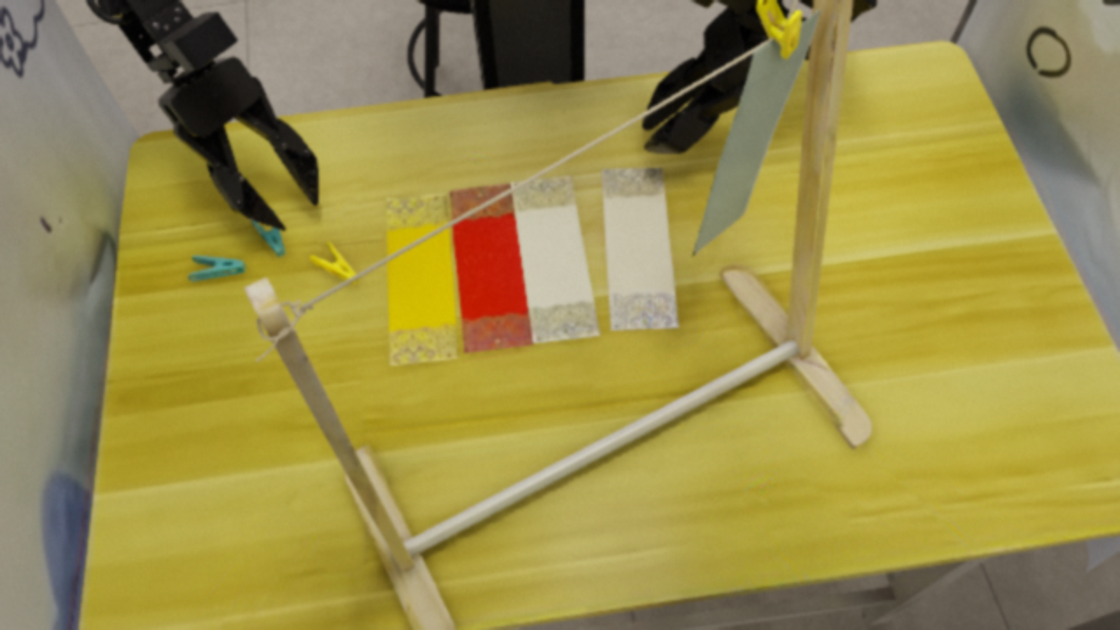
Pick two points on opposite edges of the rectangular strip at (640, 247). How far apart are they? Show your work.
True size ≈ 6.9 cm
Edges: (605, 251), (669, 245)
Apparent size = sqrt((669 - 605)^2 + (251 - 245)^2) = 64 px
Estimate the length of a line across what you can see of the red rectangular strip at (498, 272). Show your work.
True size ≈ 7.1 cm
Edges: (457, 278), (522, 269)
Apparent size = sqrt((522 - 457)^2 + (278 - 269)^2) = 66 px
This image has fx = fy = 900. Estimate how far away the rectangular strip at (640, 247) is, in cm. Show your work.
Depth = focal length * true size / apparent size = 900 * 6.9 / 64 = 97.0 cm
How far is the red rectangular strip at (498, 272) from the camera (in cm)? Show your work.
Depth = focal length * true size / apparent size = 900 * 7.1 / 66 = 96.8 cm
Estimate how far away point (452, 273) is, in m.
0.953
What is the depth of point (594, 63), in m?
2.101
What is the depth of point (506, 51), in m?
1.212
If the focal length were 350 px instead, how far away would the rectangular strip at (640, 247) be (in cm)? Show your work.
Depth = focal length * true size / apparent size = 350 * 6.9 / 64 = 37.7 cm
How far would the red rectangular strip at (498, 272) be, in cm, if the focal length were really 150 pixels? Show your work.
Depth = focal length * true size / apparent size = 150 * 7.1 / 66 = 16.1 cm
